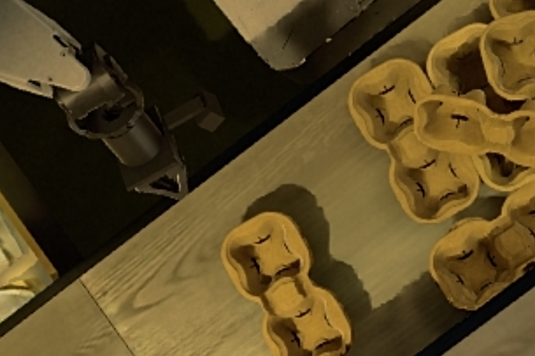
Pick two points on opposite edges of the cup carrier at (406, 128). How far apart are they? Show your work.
Real size ≈ 21.8 cm
Edge pixels: (374, 68), (454, 215)
Apparent size = √((454 − 374)² + (215 − 68)²) = 167 px
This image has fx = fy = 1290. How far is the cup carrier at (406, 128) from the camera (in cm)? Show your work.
Distance from the camera = focal length × real size ÷ apparent size = 1290 × 21.8 ÷ 167 = 168.4 cm
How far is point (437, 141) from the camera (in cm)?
166.9
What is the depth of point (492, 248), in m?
1.676
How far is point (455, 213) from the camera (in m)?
1.678
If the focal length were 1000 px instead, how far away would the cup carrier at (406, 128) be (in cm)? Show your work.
Distance from the camera = focal length × real size ÷ apparent size = 1000 × 21.8 ÷ 167 = 130.5 cm
